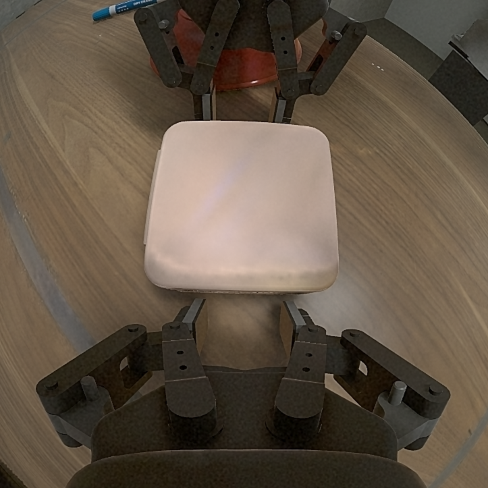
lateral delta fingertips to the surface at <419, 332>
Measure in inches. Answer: 5.4 to the right
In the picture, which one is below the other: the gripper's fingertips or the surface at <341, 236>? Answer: the gripper's fingertips
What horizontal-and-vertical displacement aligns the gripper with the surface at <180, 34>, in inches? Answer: 2.2 to the left, 8.9 up
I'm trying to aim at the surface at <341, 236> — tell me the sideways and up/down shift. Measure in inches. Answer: 2.8 to the right, 1.8 up
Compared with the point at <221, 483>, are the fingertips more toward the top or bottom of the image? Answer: top
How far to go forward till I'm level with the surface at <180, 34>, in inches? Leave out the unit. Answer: 2.0
